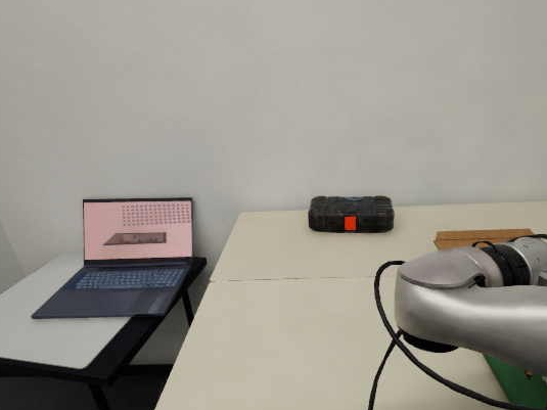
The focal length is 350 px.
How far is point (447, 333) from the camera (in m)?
0.28
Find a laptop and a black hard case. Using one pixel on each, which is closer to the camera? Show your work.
Laptop: at (142, 231), depth ≈ 124.7 cm
Black hard case: at (333, 212), depth ≈ 103.0 cm
Depths: 103.0 < 124.7
Answer: black hard case
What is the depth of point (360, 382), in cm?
57.6
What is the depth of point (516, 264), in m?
0.34
